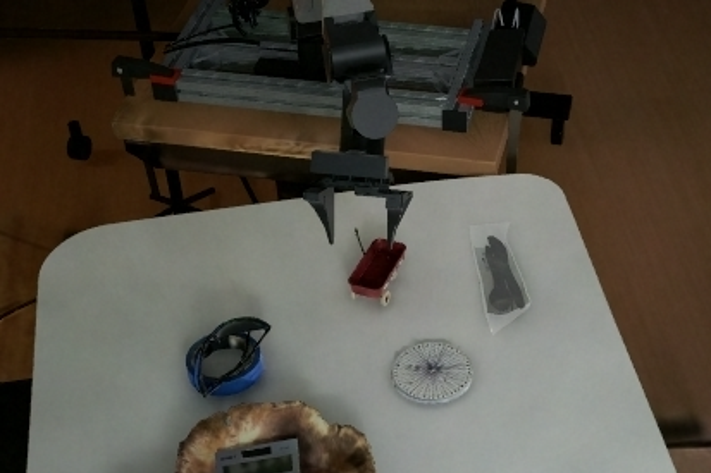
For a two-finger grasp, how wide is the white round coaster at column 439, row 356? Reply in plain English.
I'd say 0.3 feet.
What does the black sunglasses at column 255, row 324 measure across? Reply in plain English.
Just about 0.2 feet.
